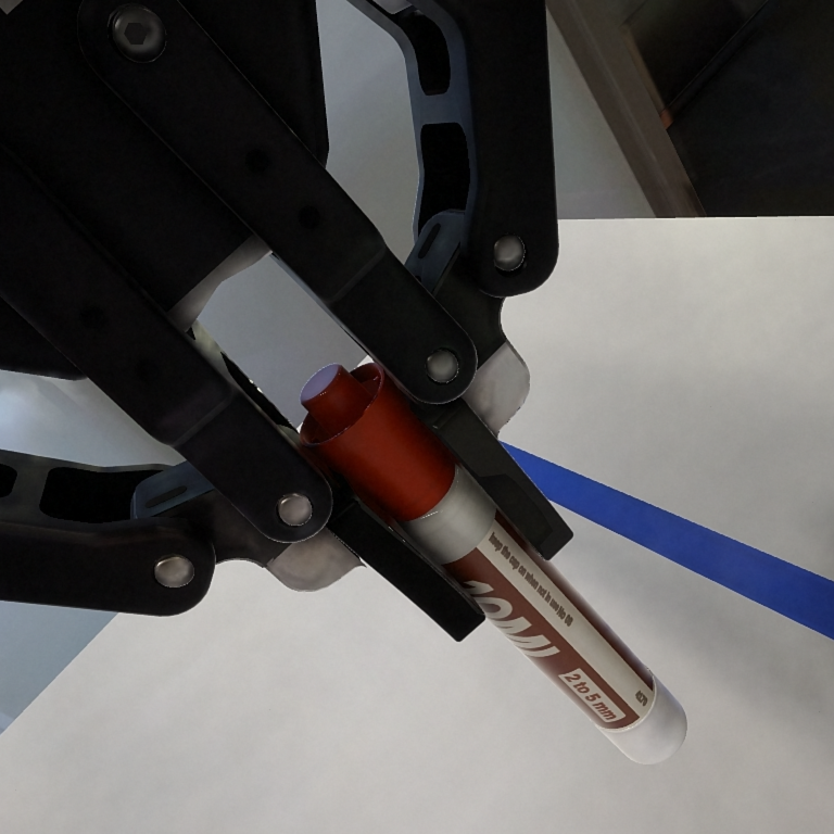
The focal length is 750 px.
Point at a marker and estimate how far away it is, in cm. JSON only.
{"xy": [466, 520], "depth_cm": 13.0}
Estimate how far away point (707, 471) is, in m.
0.400
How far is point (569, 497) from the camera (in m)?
0.448
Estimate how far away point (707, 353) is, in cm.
46.4
